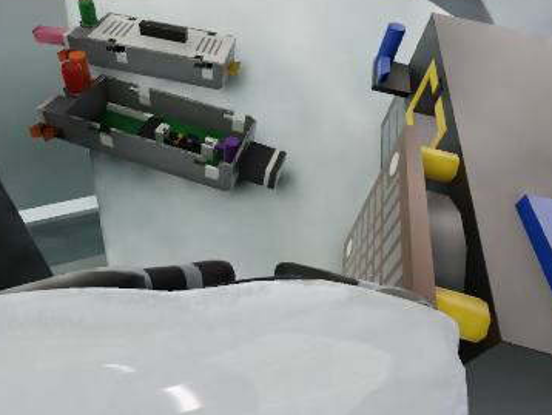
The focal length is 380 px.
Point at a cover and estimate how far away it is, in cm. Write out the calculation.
Location: (167, 42)
Opposite edges: (95, 29), (228, 53)
Size in pixels = √((228 − 95)² + (53 − 29)²) = 135 px
Actual size ≈ 15.1 cm
Distance = focal length × actual size ÷ size in pixels = 380 × 15.1 ÷ 135 = 42.5 cm
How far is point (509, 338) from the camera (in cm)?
12.6
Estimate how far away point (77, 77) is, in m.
0.329
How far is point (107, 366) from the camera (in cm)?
2.9
